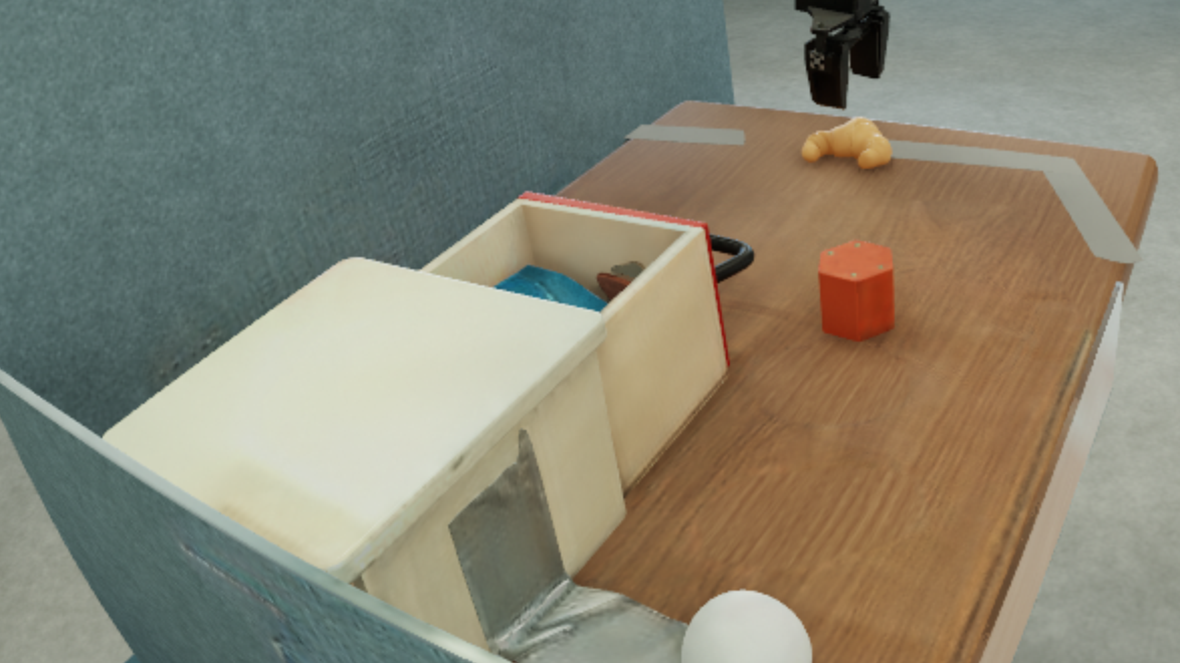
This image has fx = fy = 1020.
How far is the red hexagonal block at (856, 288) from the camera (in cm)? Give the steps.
Real span: about 5.5 cm
Endpoints: (856, 241), (856, 341)
Span in pixels = 341 - 241 = 100 px
Distance from the camera = focal length * real span / span in pixels = 1020 * 5.5 / 100 = 56.1 cm
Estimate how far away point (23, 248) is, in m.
0.39
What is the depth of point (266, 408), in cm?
36.2
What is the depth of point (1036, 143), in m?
0.73
